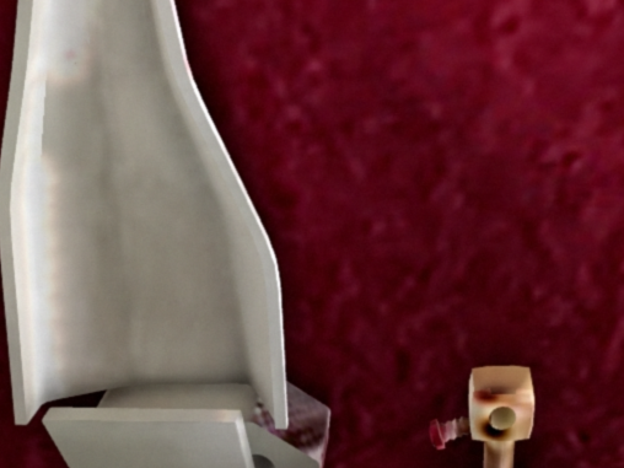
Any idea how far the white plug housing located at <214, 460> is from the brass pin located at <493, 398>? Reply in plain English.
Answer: Taking depth into account, the white plug housing located at <214, 460> and the brass pin located at <493, 398> are 35 millimetres apart.
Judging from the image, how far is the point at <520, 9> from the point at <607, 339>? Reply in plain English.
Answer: The estimated distance from the point at <607, 339> to the point at <520, 9> is 44 millimetres.
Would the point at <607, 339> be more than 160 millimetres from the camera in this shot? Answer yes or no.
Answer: no
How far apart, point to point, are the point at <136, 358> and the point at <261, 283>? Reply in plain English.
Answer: Going straight from the point at <136, 358> to the point at <261, 283> covers 25 millimetres.
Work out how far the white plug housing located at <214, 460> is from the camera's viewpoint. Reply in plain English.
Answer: The white plug housing located at <214, 460> has a depth from the camera of 100 millimetres.
